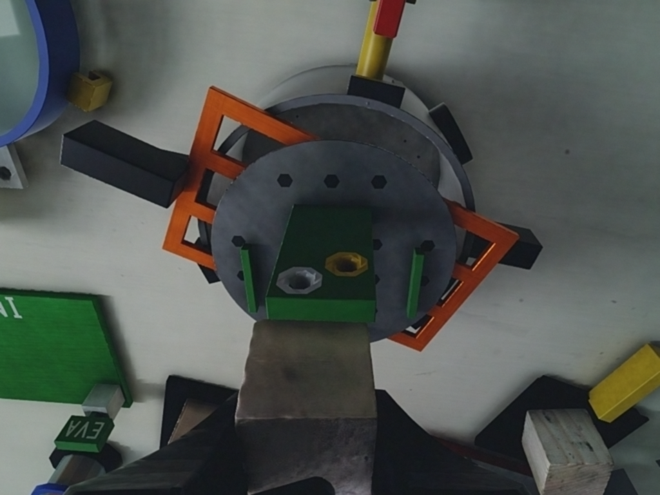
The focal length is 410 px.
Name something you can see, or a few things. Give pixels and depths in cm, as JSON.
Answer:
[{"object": "green tag", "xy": [73, 438], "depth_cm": 33.1}, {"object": "wooden cube", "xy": [563, 450], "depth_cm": 33.0}, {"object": "dark grey disc", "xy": [339, 215], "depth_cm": 17.0}]

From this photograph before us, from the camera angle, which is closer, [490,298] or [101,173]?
[101,173]

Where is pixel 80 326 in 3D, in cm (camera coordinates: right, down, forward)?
(-20.4, 6.5, 33.3)

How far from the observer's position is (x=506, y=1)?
0.674ft

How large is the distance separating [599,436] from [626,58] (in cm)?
29.0

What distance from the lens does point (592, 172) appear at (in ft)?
0.819

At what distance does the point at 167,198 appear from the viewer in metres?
0.165

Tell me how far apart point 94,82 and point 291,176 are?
13.7 centimetres

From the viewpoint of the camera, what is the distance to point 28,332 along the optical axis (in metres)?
0.341

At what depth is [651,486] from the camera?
1.383ft

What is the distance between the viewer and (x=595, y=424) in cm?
36.9

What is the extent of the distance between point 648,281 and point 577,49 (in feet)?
0.579

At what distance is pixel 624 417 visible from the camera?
36.2 cm

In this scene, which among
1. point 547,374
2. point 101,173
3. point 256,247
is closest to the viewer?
point 101,173

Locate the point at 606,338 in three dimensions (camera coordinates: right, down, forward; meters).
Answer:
(0.216, 0.071, 0.319)

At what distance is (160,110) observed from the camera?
0.245 meters

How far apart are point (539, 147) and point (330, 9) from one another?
144 millimetres

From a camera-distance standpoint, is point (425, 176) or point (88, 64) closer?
point (425, 176)
